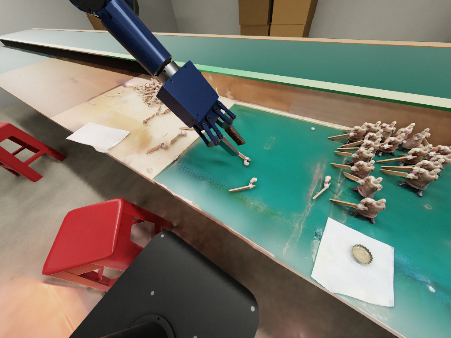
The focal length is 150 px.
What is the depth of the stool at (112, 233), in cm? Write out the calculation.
Real size ≈ 41.3 cm
Opposite edges: (89, 286), (127, 200)
Apparent size = √((127 − 89)² + (286 − 200)²) = 94 px
Depth = focal length × real size / apparent size = 150 × 41.3 / 94 = 65.9 cm
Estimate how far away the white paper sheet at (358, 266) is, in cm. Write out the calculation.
Real size ≈ 10.2 cm
Opposite edges: (350, 296), (367, 236)
Apparent size = √((367 − 350)² + (296 − 236)²) = 62 px
Depth = focal length × real size / apparent size = 150 × 10.2 / 62 = 24.7 cm
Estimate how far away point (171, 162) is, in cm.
41.5
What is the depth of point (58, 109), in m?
0.68
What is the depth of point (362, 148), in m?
0.33
